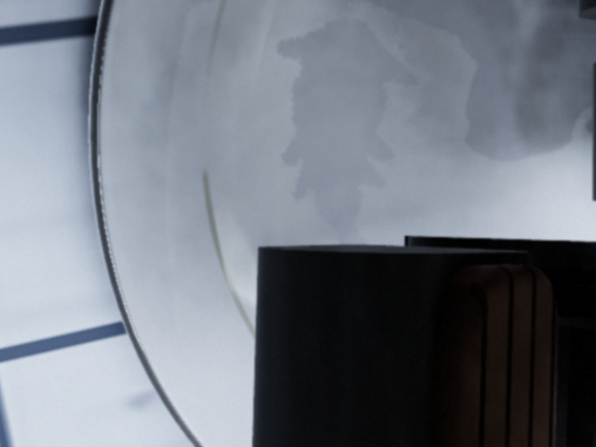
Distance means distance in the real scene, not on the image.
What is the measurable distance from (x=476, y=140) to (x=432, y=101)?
0.033ft

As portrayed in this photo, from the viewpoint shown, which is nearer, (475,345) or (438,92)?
(475,345)

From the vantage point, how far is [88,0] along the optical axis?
0.107 meters

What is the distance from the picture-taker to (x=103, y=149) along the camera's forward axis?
101mm

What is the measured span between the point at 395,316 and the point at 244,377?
78mm

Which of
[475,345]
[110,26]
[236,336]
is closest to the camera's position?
[475,345]

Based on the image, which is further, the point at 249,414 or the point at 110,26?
the point at 249,414

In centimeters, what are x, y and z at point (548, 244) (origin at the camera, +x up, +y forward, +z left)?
(-0.2, 7.0, -2.1)

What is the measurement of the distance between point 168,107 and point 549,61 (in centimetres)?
6.1

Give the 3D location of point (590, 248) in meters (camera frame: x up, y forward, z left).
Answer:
(-0.002, 0.068, -0.023)

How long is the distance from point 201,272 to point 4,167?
1.18 inches

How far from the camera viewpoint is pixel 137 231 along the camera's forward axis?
0.107 m

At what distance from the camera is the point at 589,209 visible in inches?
5.54

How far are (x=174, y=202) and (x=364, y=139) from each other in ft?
0.102

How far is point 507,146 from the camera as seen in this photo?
0.434ft

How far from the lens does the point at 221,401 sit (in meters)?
0.119

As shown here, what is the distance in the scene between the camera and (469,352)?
0.160 ft

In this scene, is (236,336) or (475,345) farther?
(236,336)

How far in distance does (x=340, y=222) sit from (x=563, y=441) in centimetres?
6.2

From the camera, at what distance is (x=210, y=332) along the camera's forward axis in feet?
0.386

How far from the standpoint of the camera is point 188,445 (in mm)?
144

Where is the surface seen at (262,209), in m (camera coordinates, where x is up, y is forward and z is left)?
(0.002, 0.121, 0.005)

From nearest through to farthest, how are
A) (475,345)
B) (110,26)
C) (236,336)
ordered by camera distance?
(475,345) < (110,26) < (236,336)
